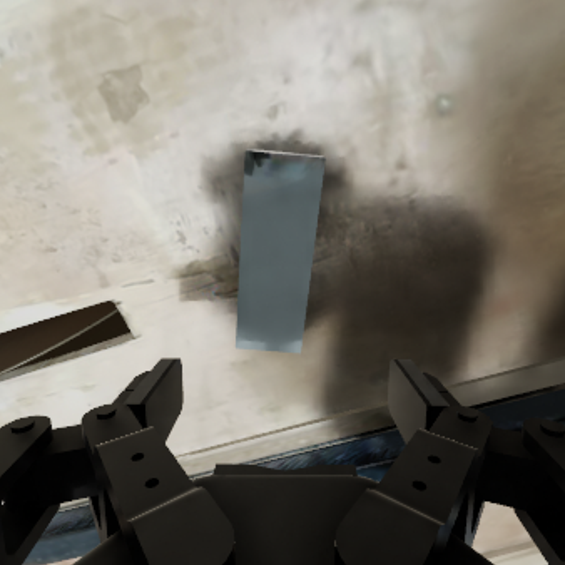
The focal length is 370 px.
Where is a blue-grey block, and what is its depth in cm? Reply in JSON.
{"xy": [296, 189], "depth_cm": 24.0}
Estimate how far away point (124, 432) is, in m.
0.092
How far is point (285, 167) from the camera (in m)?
0.235
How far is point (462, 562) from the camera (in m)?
0.059
